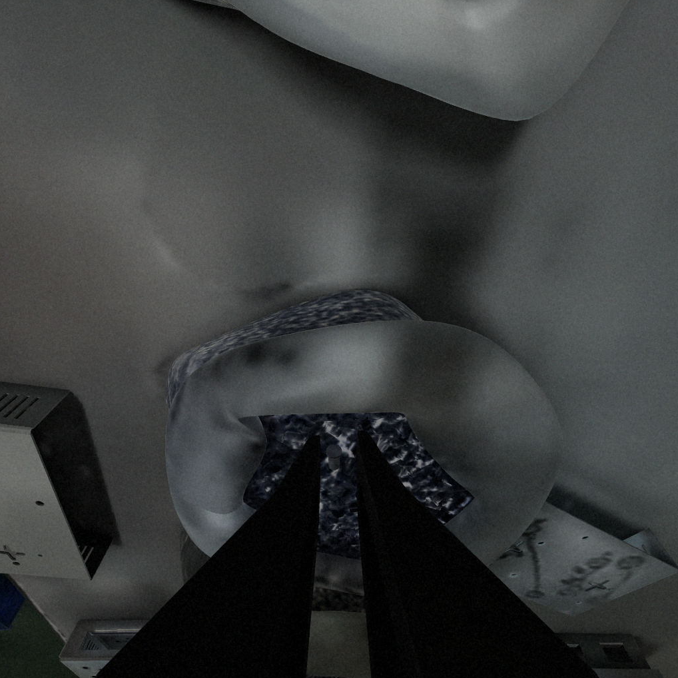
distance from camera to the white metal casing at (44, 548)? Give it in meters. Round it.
0.20 m
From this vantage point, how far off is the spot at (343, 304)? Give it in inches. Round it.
5 in
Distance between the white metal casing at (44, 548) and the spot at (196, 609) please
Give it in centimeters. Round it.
23 cm
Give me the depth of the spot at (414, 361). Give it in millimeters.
91 mm
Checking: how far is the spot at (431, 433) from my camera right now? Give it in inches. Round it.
4 in
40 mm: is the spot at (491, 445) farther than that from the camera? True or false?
true
